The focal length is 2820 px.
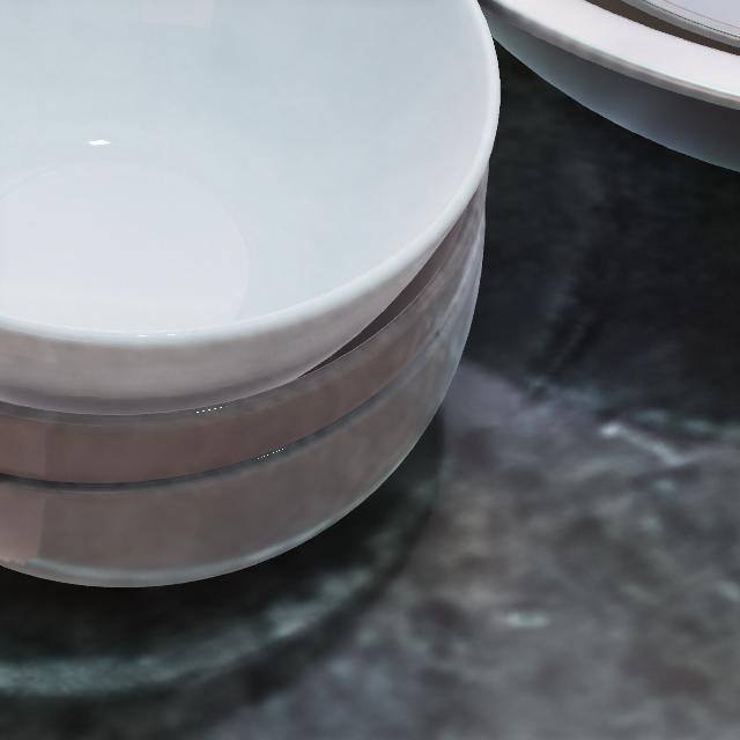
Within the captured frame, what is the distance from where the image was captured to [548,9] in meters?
0.545

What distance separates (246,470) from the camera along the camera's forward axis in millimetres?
507

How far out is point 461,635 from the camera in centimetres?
56.0

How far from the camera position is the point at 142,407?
50.1 centimetres

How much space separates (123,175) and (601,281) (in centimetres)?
11.3

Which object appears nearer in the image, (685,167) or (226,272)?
(226,272)

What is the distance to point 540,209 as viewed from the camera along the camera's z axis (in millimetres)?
636

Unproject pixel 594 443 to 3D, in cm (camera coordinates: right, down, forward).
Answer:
(4.7, 1.5, 59.2)

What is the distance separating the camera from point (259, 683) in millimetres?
554

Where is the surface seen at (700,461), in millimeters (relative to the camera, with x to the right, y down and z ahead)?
(69, 19, 587)

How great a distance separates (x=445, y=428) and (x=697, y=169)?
0.095m

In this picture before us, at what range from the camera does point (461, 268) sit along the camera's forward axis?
1.715 ft

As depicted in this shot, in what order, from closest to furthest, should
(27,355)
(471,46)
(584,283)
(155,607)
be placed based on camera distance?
1. (27,355)
2. (471,46)
3. (155,607)
4. (584,283)

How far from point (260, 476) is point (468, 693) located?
0.072m

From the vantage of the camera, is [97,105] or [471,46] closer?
[471,46]

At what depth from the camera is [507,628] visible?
1.841 ft

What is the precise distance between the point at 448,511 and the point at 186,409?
10.3 cm

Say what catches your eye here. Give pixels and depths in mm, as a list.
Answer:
- bowl (276,520): 524 mm
